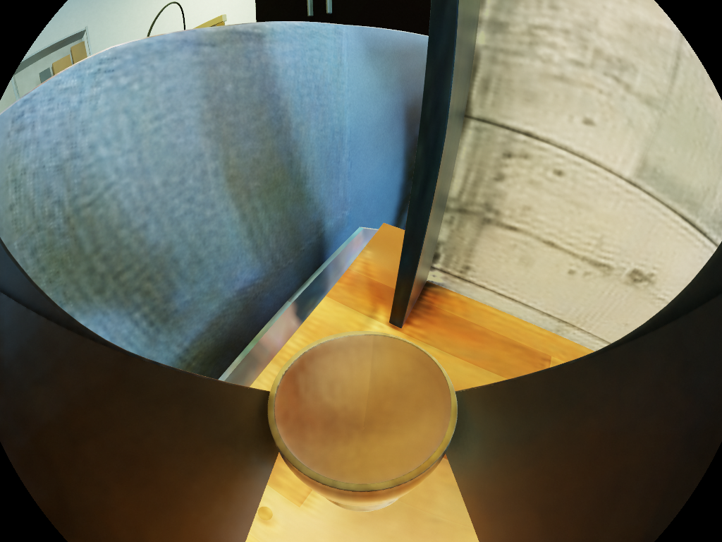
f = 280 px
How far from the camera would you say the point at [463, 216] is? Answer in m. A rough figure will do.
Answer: 0.15 m.
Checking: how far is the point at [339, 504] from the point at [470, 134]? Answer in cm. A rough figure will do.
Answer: 17 cm.
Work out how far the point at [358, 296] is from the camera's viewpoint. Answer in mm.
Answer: 189 mm.
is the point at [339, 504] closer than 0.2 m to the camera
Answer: Yes.
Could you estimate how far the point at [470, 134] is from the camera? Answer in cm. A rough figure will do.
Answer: 11 cm.
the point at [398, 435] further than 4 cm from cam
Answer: Yes.
